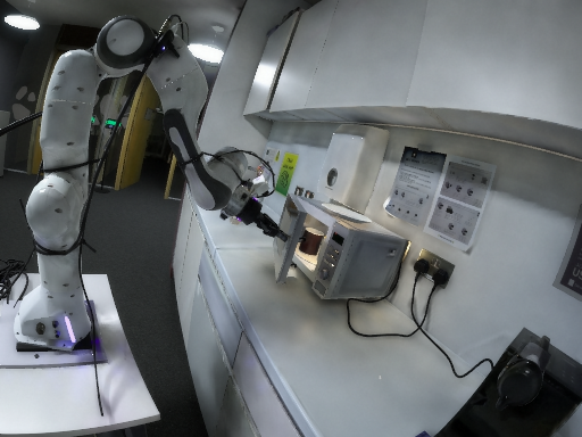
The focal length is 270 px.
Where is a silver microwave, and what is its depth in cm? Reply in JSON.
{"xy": [371, 268], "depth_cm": 83.8}
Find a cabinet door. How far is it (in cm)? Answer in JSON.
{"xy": [204, 338], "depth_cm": 97.7}
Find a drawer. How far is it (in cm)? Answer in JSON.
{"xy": [229, 331], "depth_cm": 73.5}
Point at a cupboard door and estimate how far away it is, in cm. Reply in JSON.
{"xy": [196, 241], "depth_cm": 133.3}
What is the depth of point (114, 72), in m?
0.380
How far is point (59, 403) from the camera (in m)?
0.289
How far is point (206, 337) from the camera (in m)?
0.947
